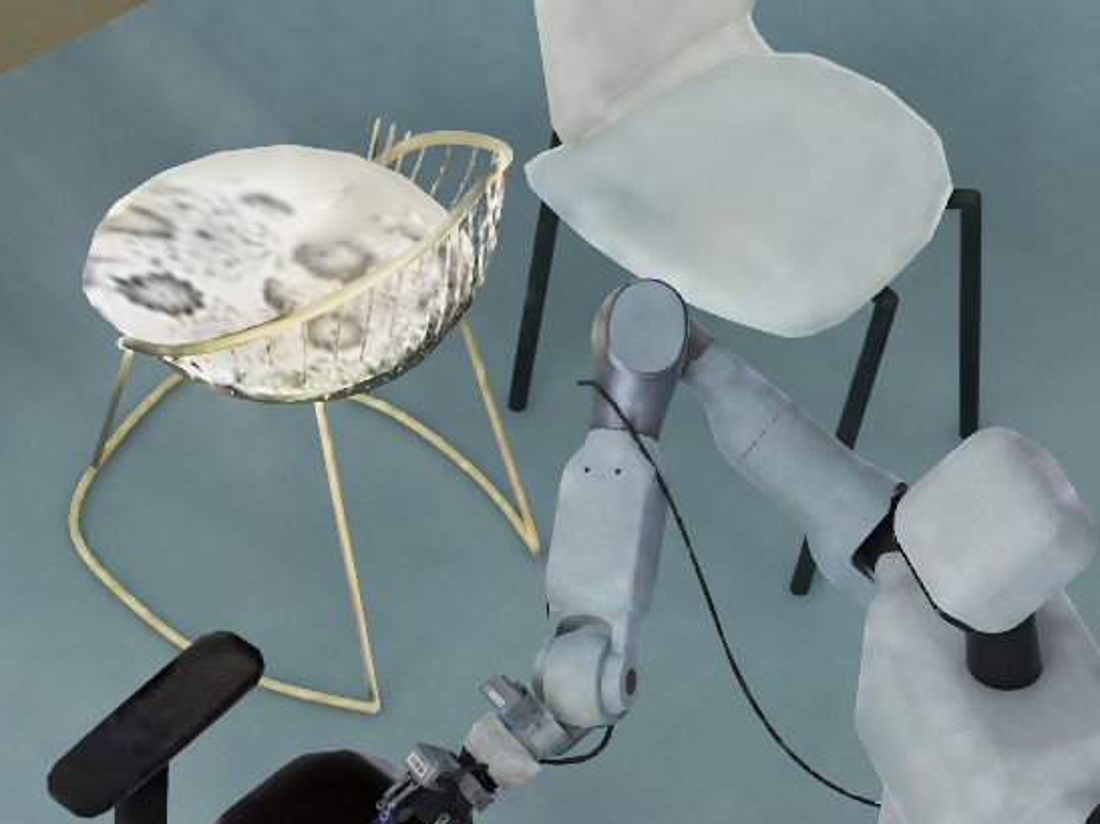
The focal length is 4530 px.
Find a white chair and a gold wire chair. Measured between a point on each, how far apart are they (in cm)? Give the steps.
White chair: pixel (775, 181), depth ≈ 526.7 cm
Gold wire chair: pixel (362, 386), depth ≈ 509.4 cm
Difference across the image ≈ 54.0 cm
Depth difference = 526.7 − 509.4 = 17.3 cm
Straight-line distance = √(difference across the image² + depth difference²) = √(54.0² + 17.3²) = 56.7 cm
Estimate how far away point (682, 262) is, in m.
5.195
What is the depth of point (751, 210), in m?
5.237
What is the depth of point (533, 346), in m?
5.610
